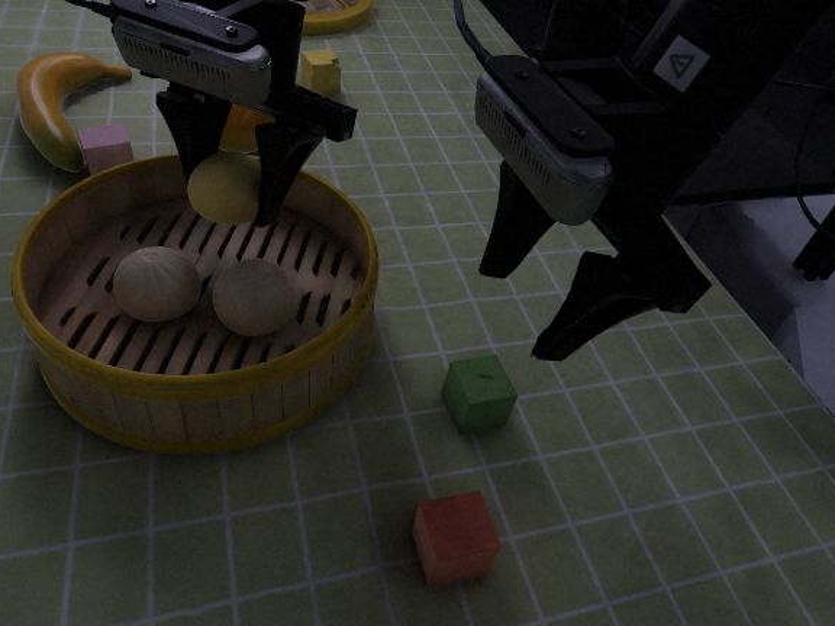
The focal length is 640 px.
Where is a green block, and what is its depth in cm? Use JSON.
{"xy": [483, 400], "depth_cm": 39.8}
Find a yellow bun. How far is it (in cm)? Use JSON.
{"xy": [226, 174], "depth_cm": 41.6}
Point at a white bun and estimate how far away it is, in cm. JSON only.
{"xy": [263, 294], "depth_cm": 39.5}
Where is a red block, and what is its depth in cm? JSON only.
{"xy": [454, 555], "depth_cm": 32.5}
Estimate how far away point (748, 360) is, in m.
0.506
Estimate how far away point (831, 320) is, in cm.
65.3
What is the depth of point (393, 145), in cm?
64.6
